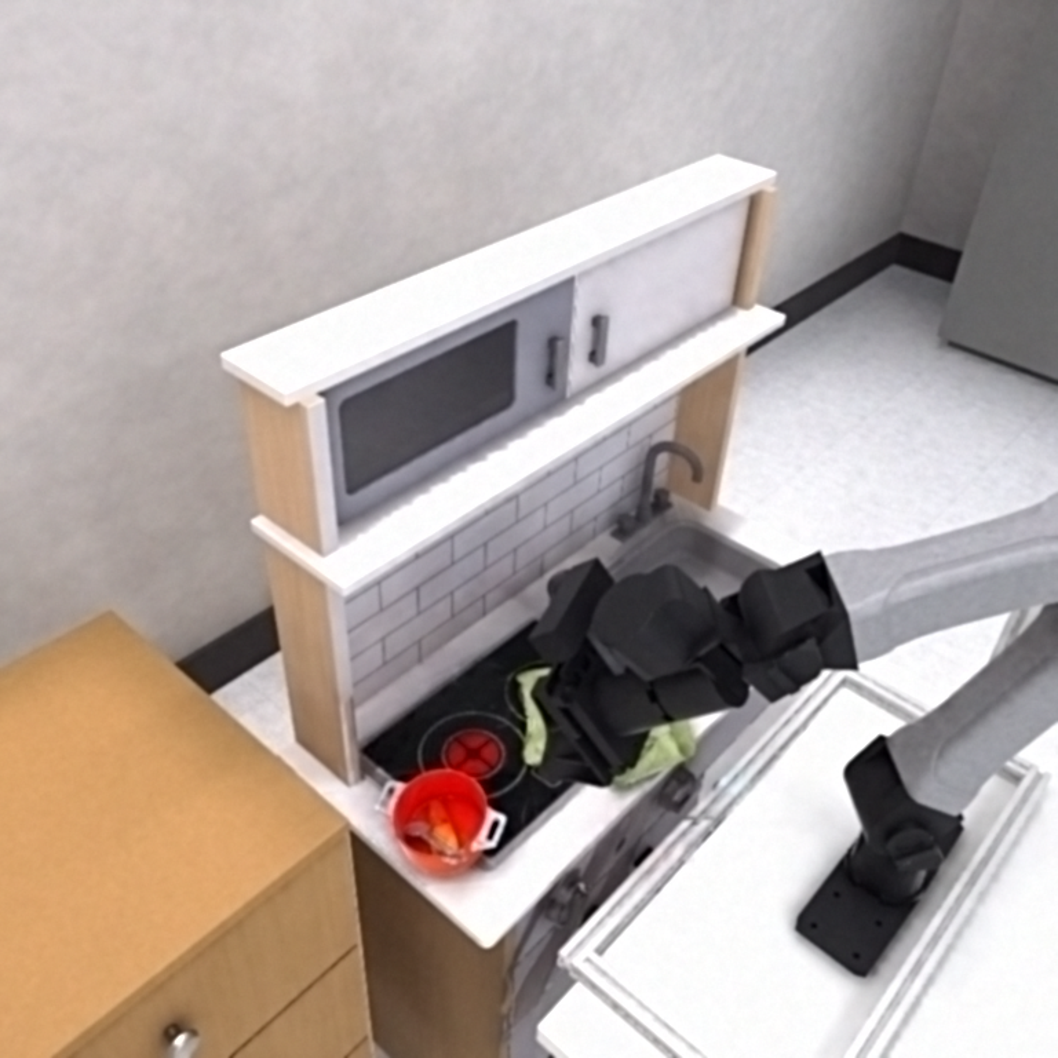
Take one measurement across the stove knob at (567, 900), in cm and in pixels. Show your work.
Actual size ≈ 5.1 cm
Edges: (560, 926), (576, 873)
Size in the image = sqrt((576 - 560)^2 + (926 - 873)^2) = 55 px
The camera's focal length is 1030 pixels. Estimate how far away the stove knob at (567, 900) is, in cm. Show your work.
Distance = focal length * actual size / size in the image = 1030 * 5.1 / 55 = 95.5 cm
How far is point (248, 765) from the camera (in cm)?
82.2
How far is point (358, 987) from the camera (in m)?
0.939
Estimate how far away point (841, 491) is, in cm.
229.6
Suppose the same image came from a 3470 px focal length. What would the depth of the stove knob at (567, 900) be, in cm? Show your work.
Distance = focal length * actual size / size in the image = 3470 * 5.1 / 55 = 321.8 cm
